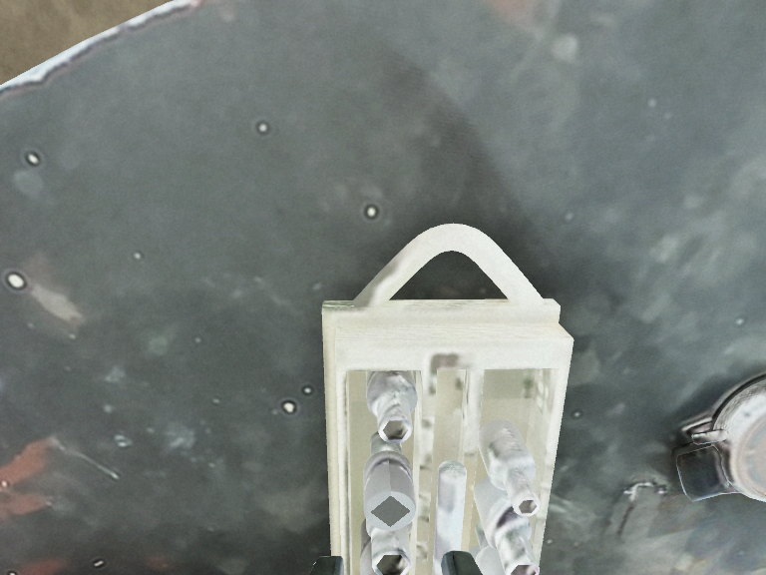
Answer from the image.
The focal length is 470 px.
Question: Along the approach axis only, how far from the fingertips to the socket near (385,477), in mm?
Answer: 20 millimetres

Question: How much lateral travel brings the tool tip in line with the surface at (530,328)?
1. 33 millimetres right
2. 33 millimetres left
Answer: 1

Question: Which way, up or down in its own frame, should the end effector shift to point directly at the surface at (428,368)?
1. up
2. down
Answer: 1

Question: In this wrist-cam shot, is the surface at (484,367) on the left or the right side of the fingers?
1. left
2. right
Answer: 2

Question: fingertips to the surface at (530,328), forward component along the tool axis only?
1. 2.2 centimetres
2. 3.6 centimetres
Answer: 2

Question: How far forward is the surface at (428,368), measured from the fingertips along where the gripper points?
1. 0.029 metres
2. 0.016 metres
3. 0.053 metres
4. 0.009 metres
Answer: 1

